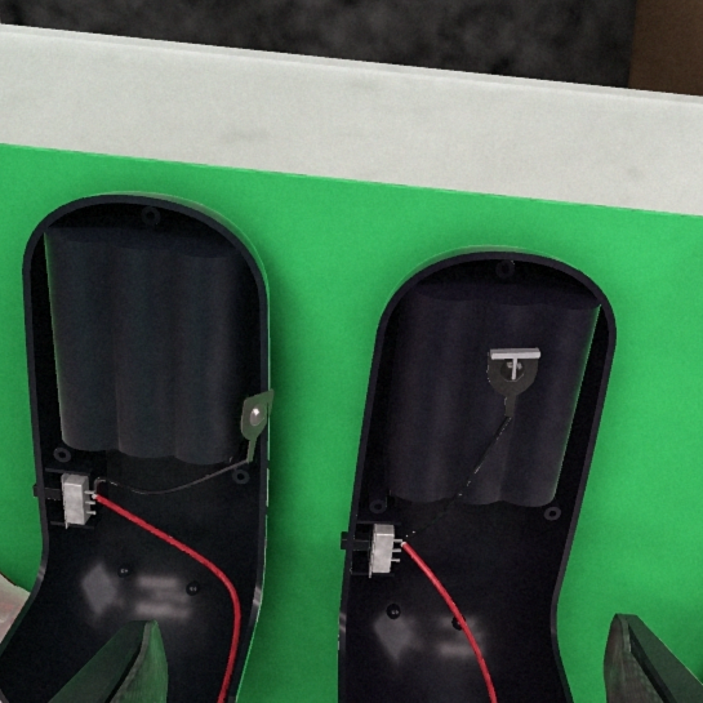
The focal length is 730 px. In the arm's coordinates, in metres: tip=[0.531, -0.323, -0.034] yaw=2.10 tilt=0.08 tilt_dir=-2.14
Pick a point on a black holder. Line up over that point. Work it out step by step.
Black holder: pixel (510, 457)
Where the gripper would land: (399, 456)
Gap right in the picture ≈ 0.026 m
Gap up in the picture ≈ -0.001 m
Picture right, in the arm's axes = (cos(yaw), sin(yaw)) = (cos(2.10), sin(2.10)) = (-0.505, 0.863)
Picture up, in the arm's axes = (-sin(yaw), cos(yaw)) = (-0.863, -0.505)
Move = gap right * picture right + gap up * picture up = 0.026 * (-0.505, 0.863) + (-0.001) * (-0.863, -0.505) = (-0.012, 0.023) m
New position = tip + move = (0.531, -0.323) + (-0.012, 0.023) = (0.519, -0.300) m
Distance to move = sqrt((-0.012)^2 + 0.023^2) = 0.026 m
Lined up before the move (within 0.02 m)? 0.026 >= 0.02, so no
